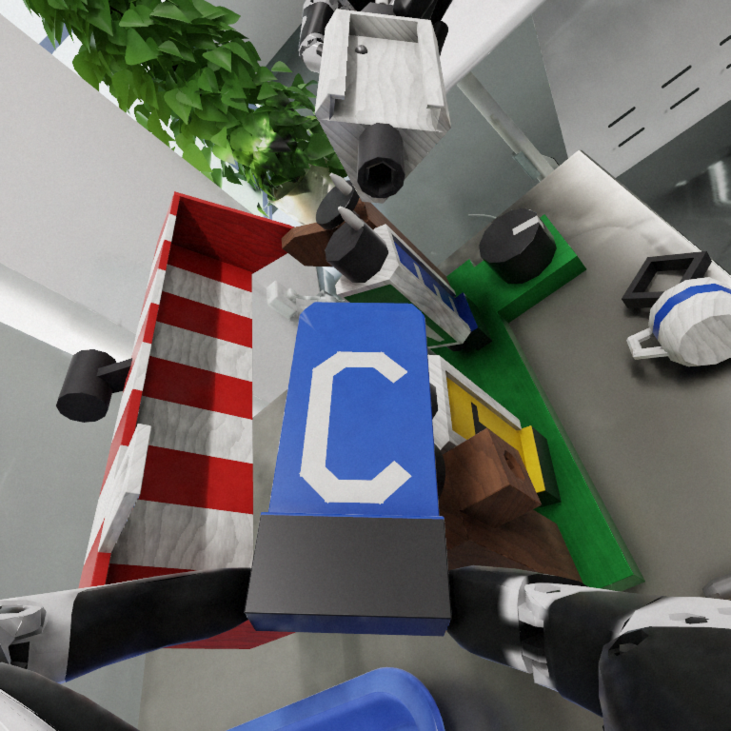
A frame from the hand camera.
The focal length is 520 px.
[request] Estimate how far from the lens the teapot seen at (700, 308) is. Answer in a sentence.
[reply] The distance from the camera to the teapot seen at (700, 308) is 0.232 metres.
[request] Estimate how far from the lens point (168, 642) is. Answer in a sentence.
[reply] The distance from the camera to point (168, 642) is 0.084 metres.
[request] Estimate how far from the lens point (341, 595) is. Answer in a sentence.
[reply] The distance from the camera to point (341, 595) is 0.091 metres.
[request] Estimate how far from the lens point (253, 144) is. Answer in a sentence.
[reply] The distance from the camera to point (253, 144) is 1.753 metres.
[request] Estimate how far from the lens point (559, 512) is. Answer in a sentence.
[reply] The distance from the camera to point (559, 512) is 0.258 metres.
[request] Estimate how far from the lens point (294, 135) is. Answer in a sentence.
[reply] The distance from the camera to point (294, 135) is 1.789 metres.
